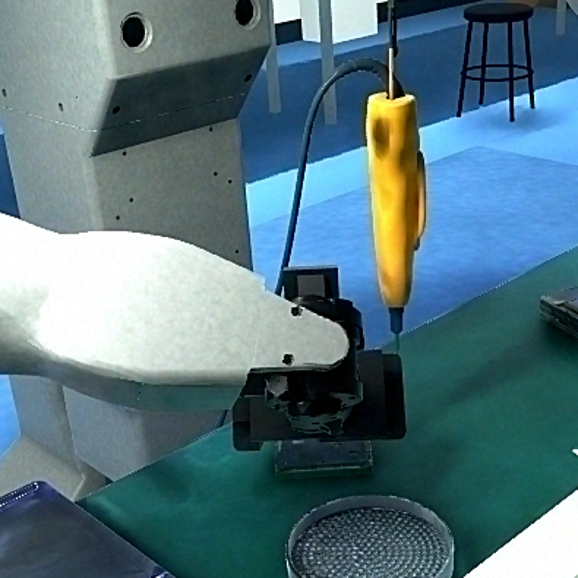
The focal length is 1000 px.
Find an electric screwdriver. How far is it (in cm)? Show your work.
Location: (397, 157)
Endpoints: (372, 196), (425, 192)
Size in the image = √((425 − 372)² + (196 − 192)²) = 53 px
Physical size ≈ 4.2 cm
Depth = focal length × physical size / size in the image = 1000 × 4.2 / 53 = 79.2 cm
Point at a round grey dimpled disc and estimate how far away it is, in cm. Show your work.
Location: (414, 574)
Endpoints: (287, 557), (453, 557)
Size in the image = 453 − 287 = 166 px
Physical size ≈ 11.8 cm
Depth = focal length × physical size / size in the image = 1000 × 11.8 / 166 = 71.1 cm
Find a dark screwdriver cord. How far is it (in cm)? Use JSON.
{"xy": [372, 63], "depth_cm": 74.1}
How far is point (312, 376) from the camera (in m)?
0.603
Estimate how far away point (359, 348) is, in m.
0.647
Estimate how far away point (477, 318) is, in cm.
107.6
